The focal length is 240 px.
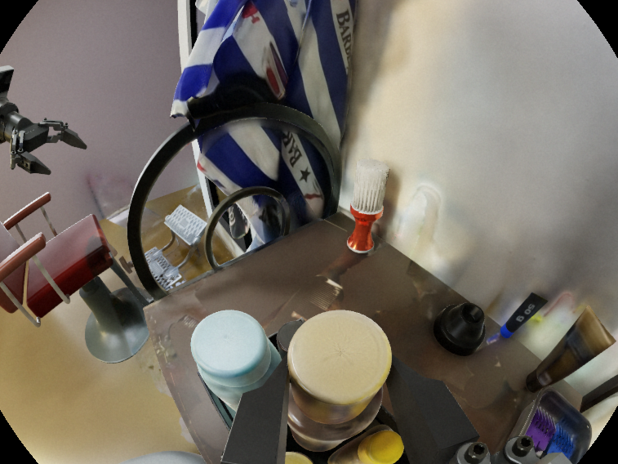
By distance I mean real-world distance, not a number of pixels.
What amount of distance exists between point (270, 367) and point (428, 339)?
24.4 centimetres

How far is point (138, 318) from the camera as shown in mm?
1107

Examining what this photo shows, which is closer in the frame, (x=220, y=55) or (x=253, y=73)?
(x=220, y=55)

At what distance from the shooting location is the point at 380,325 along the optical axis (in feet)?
0.98

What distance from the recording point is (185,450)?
639 millimetres

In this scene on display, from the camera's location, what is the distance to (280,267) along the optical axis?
0.39m

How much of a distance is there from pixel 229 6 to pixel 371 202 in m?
0.32

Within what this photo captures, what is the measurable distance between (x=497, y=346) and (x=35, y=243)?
3.989 feet

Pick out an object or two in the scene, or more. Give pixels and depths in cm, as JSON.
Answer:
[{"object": "brown squeeze tube", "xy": [544, 372], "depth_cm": 16.6}, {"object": "black squeeze tube", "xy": [531, 301], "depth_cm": 22.0}, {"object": "neck duster brush", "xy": [372, 205], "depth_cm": 35.5}]

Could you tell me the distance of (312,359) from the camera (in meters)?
0.08

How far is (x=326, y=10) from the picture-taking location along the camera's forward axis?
0.787 feet

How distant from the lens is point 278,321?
0.31 meters

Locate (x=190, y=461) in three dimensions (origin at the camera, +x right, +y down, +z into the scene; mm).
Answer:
(-377, 731, 469)

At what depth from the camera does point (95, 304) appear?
35.07 inches

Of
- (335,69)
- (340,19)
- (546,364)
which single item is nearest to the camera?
(546,364)

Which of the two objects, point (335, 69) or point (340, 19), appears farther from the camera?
point (335, 69)

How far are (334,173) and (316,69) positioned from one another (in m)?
0.20

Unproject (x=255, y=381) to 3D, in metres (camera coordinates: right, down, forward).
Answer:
(-0.030, 0.085, 0.120)
